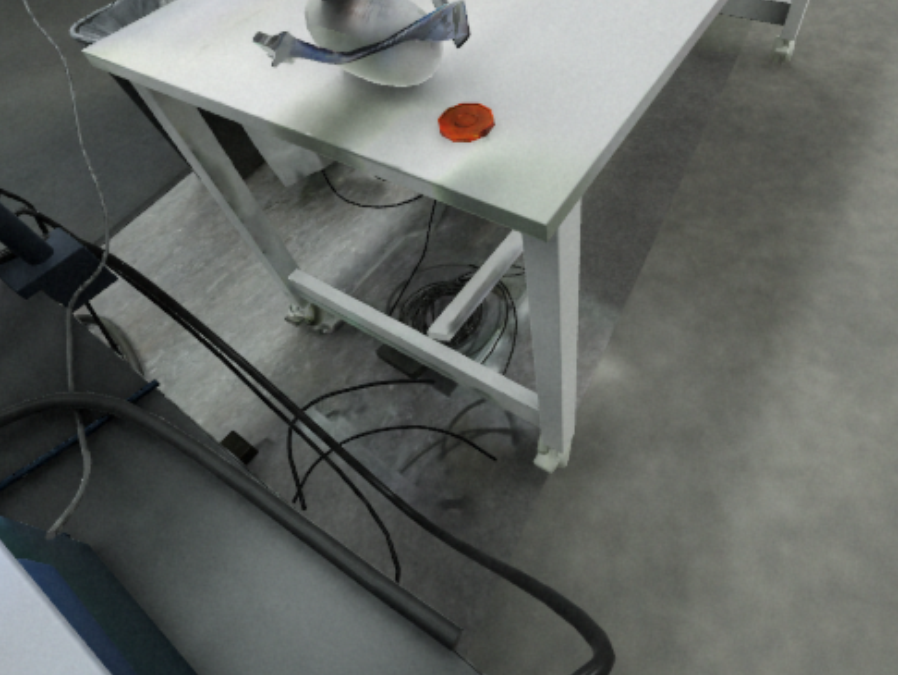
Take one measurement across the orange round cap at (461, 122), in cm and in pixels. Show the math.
Actual size ≈ 6.4 cm
Opposite edges: (437, 122), (495, 122)
Size in the image = 495 − 437 = 58 px
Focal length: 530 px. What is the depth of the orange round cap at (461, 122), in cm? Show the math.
Distance from the camera = focal length × actual size / size in the image = 530 × 6.4 / 58 = 58.5 cm
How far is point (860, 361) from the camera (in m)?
1.18
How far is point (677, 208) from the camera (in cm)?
151.0
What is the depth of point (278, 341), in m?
1.34
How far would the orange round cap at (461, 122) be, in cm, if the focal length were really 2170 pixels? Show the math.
Distance from the camera = focal length × actual size / size in the image = 2170 × 6.4 / 58 = 239.4 cm
